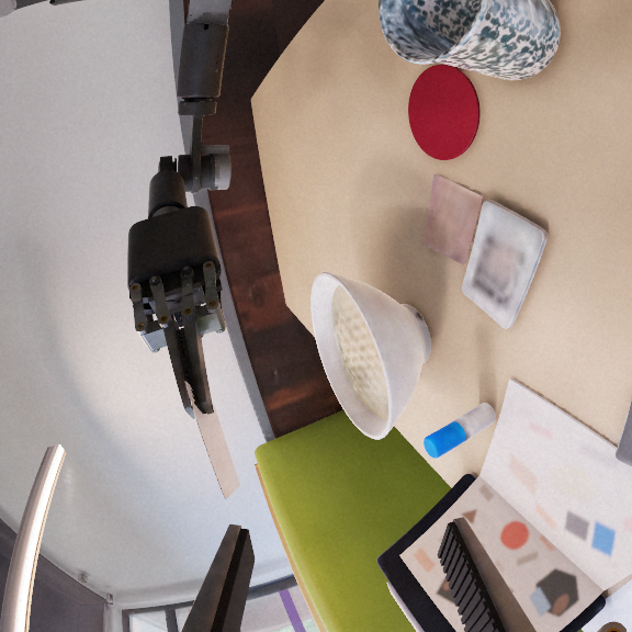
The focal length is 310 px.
You're trying to reach the spot at pixel [385, 320]. Move left or right?
=> From what I can see, right.
You're trying to reach the red round coaster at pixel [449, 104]. Move left or right?
=> From what I can see, right.
You're trying to reach the black tablet located at [387, 561]. Move left or right?
=> From what I can see, right.
